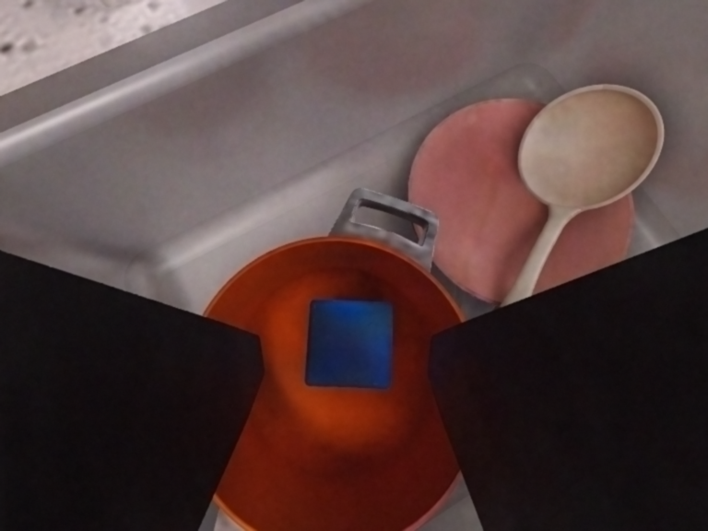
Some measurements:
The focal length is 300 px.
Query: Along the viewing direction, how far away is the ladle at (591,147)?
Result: 130 mm
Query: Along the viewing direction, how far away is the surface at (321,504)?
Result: 94 mm
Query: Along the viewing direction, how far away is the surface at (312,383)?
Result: 98 mm
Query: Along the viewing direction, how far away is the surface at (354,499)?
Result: 96 mm
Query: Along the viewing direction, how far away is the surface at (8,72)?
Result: 78 mm
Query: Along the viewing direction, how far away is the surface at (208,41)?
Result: 77 mm
